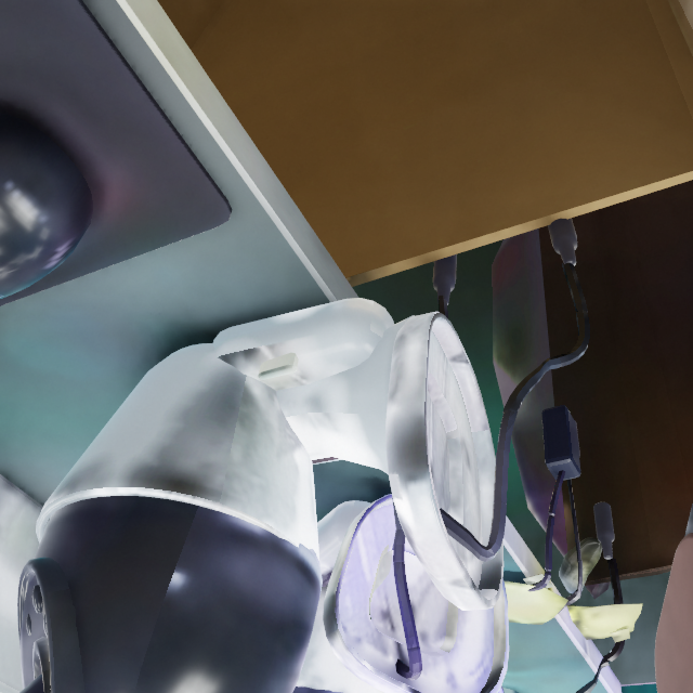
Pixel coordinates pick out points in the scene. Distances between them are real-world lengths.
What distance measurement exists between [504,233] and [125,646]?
0.259 m

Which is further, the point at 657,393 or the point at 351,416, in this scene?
the point at 657,393

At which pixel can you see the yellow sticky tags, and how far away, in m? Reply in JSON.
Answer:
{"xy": [585, 620], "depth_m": 0.426}

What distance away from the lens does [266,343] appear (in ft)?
0.928

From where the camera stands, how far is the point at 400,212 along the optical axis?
1.405 feet

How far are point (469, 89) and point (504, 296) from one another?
492 mm

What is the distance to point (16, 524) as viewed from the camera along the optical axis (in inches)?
15.88

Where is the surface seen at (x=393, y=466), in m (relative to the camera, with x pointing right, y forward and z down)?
(0.014, 0.217, 0.035)

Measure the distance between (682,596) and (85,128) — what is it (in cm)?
22.3

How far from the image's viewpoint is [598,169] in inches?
14.59

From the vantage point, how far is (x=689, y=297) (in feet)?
2.292

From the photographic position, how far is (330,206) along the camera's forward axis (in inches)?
18.52

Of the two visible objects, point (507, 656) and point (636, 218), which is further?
point (636, 218)

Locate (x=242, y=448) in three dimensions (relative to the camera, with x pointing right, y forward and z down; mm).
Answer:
(-36, 257, 35)

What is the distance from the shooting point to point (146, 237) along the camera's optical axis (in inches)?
10.70

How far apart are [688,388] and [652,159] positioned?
0.338m

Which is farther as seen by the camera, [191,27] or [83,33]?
[191,27]

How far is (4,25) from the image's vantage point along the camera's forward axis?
0.221 metres

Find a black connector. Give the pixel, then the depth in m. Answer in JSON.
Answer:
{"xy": [557, 456], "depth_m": 0.421}
